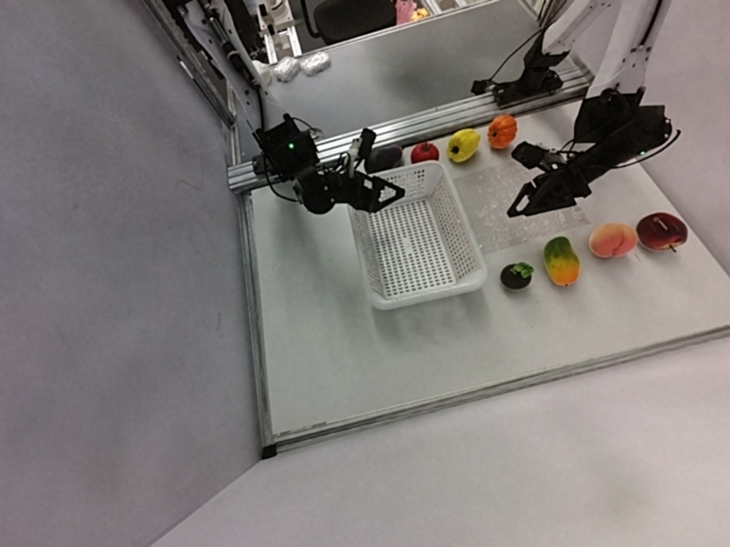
Input: Tell me: the pinkish-orange peach at (609,237) or the orange pumpkin at (505,133), which is nearer the camera?
Output: The pinkish-orange peach is the nearer one.
Input: Which is the far one, the yellow bell pepper at (469,141) or pixel (140,525)?
Output: That would be the yellow bell pepper at (469,141).
Input: Compute the depth of the white plastic basket at (434,172) in camera coordinates. Roughly is fine.
Output: Around 64 centimeters.
Input: Straight-line distance, the yellow bell pepper at (469,141) to the orange pumpkin at (505,133)? Roughly is fine.
Output: Looks like 10 centimeters.
Input: How far from the camera would you say the dark round produce at (518,275) is? Roughly is fine.
Output: The dark round produce at (518,275) sits about 55 centimeters away.
